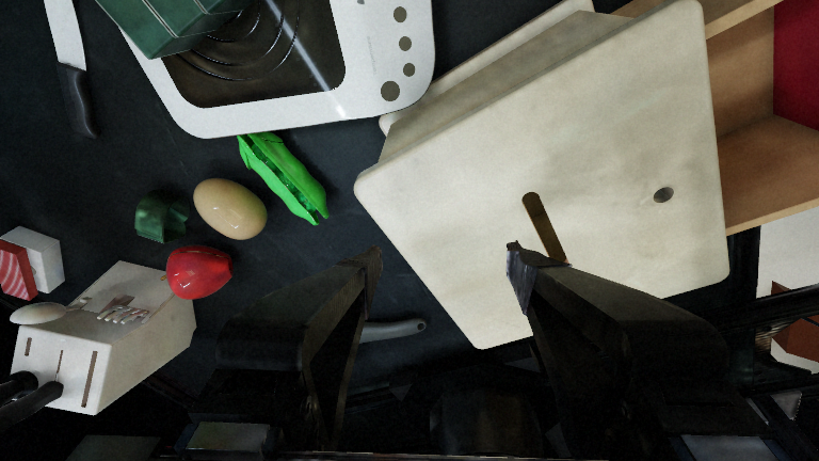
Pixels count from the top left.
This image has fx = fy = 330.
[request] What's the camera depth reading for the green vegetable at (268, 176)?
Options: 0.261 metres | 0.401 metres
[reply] 0.261 metres
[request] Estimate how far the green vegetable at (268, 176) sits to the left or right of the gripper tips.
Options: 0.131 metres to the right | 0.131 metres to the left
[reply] 0.131 metres to the left
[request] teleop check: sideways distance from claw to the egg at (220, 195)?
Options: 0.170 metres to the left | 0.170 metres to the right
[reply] 0.170 metres to the left
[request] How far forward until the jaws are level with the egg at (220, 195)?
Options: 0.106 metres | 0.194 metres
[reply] 0.106 metres
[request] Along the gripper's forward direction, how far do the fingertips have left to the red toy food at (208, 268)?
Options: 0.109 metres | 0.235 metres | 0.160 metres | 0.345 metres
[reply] 0.109 metres
